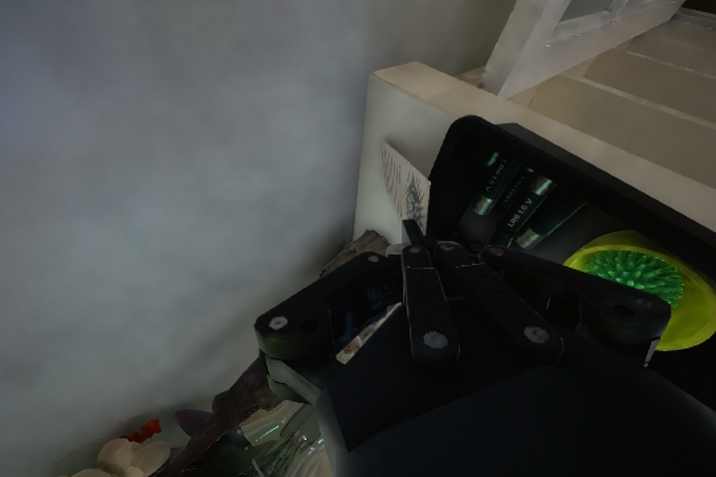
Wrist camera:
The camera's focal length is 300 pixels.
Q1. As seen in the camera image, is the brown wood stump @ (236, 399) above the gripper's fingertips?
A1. No.

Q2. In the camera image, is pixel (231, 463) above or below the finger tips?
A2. Below.

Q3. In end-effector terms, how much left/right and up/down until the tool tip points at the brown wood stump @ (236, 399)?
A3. Left by 5.8 inches and down by 7.2 inches.

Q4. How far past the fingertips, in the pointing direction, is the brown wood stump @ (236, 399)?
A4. ~1.4 inches.

